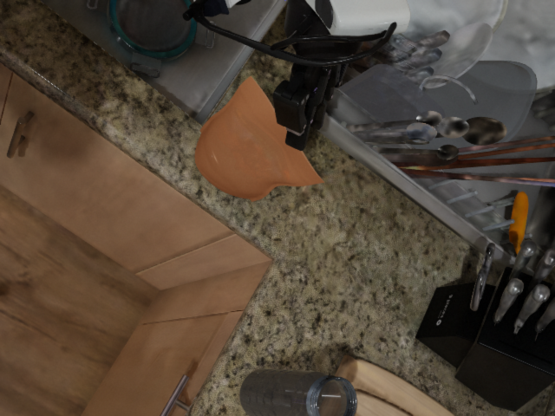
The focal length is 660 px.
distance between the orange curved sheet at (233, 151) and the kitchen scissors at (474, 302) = 380 mm.
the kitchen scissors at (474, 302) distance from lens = 882 mm.
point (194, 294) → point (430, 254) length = 501 mm.
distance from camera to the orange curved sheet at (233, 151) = 830 mm.
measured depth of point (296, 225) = 978 mm.
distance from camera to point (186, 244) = 1218 mm.
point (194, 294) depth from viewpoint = 1334 mm.
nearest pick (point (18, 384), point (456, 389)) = Point (456, 389).
